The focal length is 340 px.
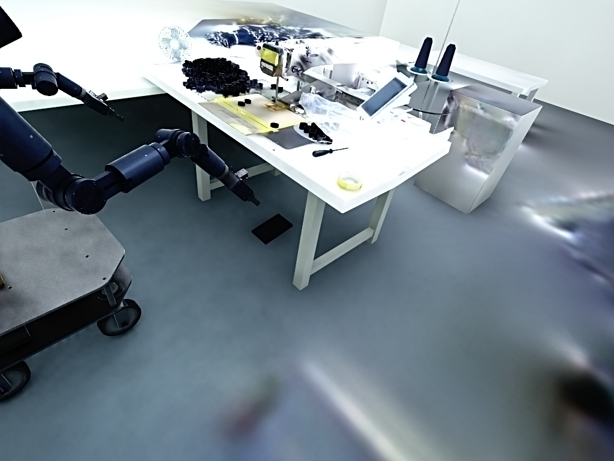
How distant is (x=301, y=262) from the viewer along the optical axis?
64.80 inches

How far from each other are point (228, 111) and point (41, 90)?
0.681 metres

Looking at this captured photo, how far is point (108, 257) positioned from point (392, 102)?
1208 millimetres

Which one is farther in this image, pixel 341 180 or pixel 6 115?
pixel 341 180

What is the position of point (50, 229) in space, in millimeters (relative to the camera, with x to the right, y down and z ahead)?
(-993, -3, 1298)

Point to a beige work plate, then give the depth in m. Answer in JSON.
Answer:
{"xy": [262, 119], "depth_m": 1.493}

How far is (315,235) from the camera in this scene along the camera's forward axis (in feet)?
5.057

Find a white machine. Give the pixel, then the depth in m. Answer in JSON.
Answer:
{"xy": [344, 74], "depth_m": 1.911}

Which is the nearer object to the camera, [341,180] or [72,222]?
[341,180]

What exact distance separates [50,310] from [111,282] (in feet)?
0.908

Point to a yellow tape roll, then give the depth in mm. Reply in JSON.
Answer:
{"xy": [345, 174], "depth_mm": 1189}

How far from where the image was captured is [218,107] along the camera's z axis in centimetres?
153.3

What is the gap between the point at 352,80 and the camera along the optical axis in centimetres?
189.0

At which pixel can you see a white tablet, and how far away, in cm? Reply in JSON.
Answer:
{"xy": [388, 101], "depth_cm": 129.6}

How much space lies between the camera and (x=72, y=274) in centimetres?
115.4

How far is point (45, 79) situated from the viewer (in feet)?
3.970

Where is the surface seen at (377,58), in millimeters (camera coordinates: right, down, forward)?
(400, -975, 1905)

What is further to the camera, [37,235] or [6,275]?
[37,235]

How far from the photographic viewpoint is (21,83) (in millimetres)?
1207

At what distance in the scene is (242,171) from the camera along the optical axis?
1064 millimetres

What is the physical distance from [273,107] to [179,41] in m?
0.879

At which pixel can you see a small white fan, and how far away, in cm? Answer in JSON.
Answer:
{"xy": [177, 41], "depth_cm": 195.1}
